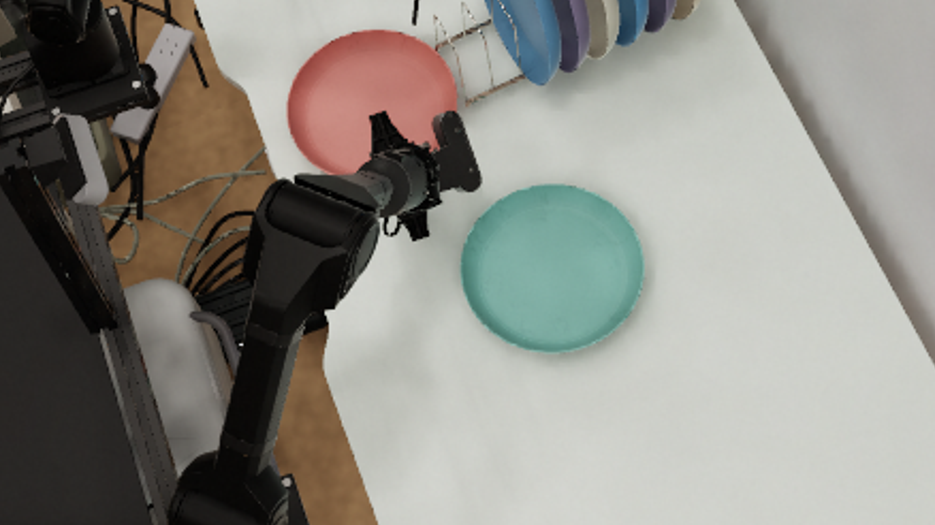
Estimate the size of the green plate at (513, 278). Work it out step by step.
Actual size ≈ 19.5 cm
Opposite edges: (491, 330), (614, 207)
Apparent size = √((614 − 491)² + (330 − 207)²) = 174 px
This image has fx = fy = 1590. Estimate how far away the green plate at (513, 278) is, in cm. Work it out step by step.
Distance from the camera = focal length × actual size ÷ apparent size = 1590 × 19.5 ÷ 174 = 178.2 cm
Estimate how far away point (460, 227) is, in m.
1.80
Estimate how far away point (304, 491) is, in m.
2.51
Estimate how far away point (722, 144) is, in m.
1.79
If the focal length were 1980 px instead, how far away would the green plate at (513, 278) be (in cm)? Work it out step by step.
Distance from the camera = focal length × actual size ÷ apparent size = 1980 × 19.5 ÷ 174 = 221.9 cm
